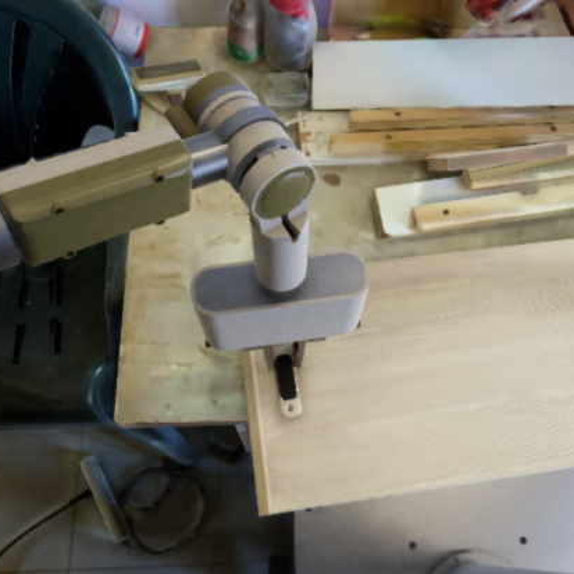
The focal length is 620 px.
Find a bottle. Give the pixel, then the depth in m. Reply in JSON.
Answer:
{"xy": [252, 10], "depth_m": 0.827}

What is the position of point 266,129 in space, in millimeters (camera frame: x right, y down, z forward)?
(-13, -102, 406)

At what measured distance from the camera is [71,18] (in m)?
0.809

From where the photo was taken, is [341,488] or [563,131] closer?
[341,488]

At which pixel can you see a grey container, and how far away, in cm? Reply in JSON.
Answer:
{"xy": [293, 36], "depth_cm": 82.3}

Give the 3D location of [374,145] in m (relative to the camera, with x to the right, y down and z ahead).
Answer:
(0.115, -0.185, 0.810)

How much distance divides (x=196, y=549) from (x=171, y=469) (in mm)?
184

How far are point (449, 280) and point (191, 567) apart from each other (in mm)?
948

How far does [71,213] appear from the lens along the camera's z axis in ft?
1.169

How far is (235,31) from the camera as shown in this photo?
2.796 feet

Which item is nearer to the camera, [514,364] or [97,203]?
[97,203]

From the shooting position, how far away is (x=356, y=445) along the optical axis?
669 millimetres

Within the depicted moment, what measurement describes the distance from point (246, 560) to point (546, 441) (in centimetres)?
88.3

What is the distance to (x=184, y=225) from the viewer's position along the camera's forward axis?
2.605 feet

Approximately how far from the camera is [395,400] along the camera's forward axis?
0.689 meters

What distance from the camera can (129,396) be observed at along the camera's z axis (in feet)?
2.314

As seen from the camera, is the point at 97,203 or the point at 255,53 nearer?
the point at 97,203

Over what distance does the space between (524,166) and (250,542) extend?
3.265 ft

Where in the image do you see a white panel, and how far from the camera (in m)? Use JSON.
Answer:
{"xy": [495, 77], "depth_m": 0.828}

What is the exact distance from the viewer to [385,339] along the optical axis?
2.356 feet
